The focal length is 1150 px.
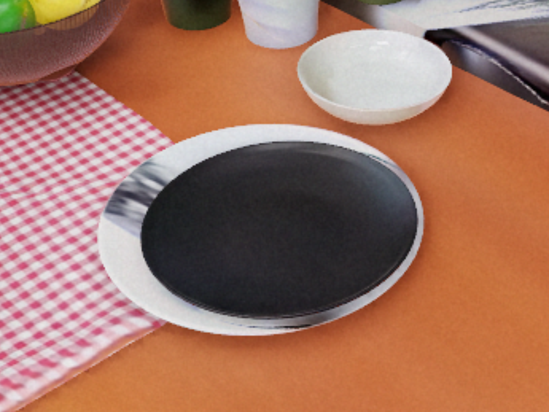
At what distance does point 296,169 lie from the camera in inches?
38.96

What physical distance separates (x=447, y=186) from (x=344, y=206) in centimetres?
9.8

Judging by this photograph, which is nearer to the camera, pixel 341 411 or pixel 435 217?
pixel 341 411

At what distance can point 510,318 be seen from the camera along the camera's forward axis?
0.85m

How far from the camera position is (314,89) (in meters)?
1.08

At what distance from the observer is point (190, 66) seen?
1.16m

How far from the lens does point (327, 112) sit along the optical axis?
1.08 m

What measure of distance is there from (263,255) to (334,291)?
0.08 m

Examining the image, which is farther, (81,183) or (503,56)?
(503,56)

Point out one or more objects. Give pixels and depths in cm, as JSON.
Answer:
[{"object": "yellow lemon", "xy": [59, 0], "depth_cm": 103.1}, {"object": "small white bowl", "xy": [352, 81], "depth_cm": 111.2}, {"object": "black plate", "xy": [276, 231], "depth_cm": 93.4}]

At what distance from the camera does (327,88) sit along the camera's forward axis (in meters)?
1.10

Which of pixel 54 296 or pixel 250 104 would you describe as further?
pixel 250 104

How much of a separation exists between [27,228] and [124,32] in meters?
0.33

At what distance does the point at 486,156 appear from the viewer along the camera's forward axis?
101.2 cm

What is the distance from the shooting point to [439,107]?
42.42 inches

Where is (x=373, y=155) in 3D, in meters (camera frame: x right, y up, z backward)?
(0.085, 0.044, -0.990)

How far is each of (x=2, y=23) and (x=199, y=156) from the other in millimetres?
207

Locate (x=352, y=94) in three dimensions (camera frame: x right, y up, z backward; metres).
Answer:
(0.075, 0.107, -1.095)
